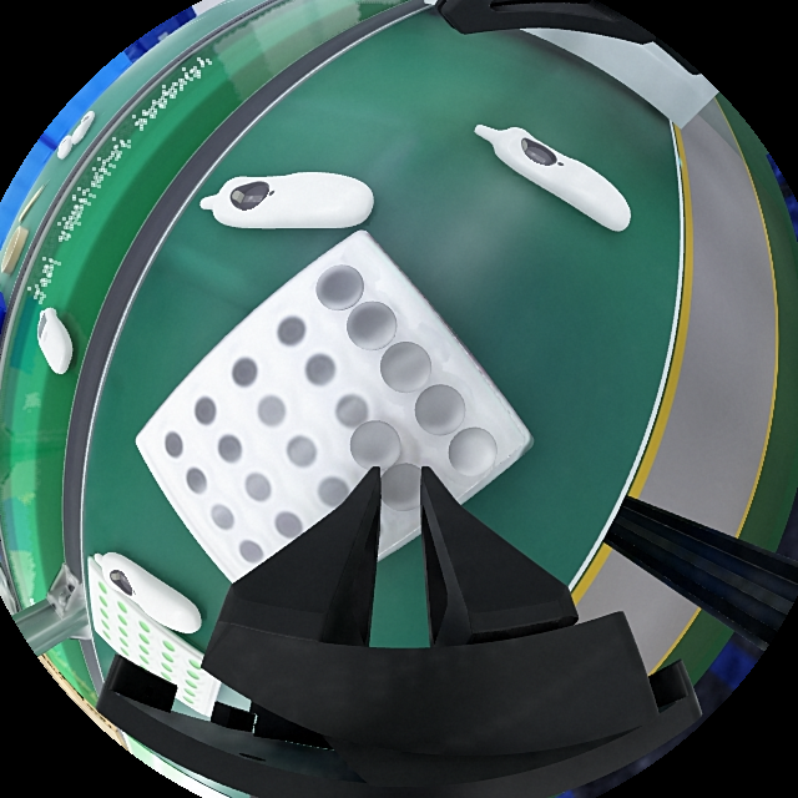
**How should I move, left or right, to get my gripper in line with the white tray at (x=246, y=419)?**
left

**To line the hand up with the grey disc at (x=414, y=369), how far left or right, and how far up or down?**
0.005 metres right, then 0.036 metres up

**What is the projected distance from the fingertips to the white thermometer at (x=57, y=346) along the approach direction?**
0.058 metres

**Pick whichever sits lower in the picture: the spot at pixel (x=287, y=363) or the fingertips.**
the fingertips

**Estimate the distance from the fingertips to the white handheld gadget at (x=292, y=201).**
0.148 metres

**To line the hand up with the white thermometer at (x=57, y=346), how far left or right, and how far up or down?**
0.300 metres left, then 0.055 metres up

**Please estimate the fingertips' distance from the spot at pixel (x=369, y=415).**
0.027 metres

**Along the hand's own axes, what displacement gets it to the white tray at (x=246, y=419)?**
0.066 metres left, then 0.018 metres up, then 0.013 metres forward

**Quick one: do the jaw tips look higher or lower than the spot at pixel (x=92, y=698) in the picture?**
higher

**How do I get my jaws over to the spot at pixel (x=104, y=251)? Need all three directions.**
0.280 metres left, then 0.126 metres up, then 0.122 metres forward

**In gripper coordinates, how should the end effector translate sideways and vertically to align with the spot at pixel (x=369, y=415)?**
0.012 metres left, then 0.019 metres up

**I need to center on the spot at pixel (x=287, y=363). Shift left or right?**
left

